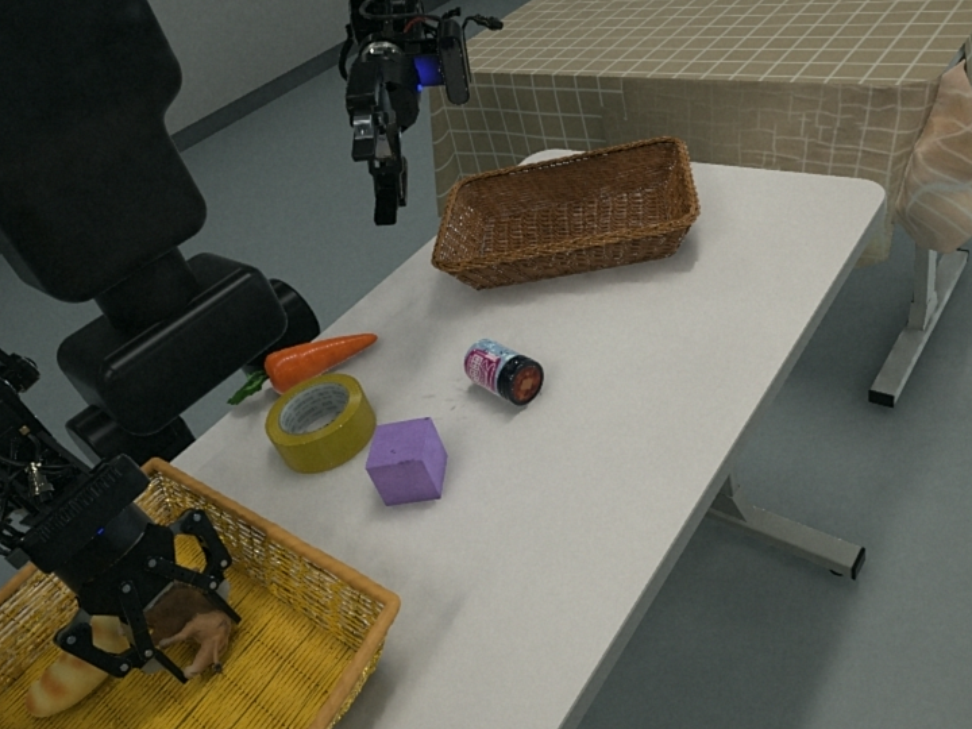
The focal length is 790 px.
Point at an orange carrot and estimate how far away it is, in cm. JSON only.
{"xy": [285, 361], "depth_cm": 95.7}
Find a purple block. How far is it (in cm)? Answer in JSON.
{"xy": [415, 467], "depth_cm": 75.6}
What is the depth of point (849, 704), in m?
1.250
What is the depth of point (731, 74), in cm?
141.7
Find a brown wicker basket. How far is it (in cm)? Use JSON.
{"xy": [547, 251], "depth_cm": 97.8}
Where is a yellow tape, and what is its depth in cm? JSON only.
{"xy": [328, 442], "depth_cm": 83.4}
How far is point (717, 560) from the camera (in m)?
1.508
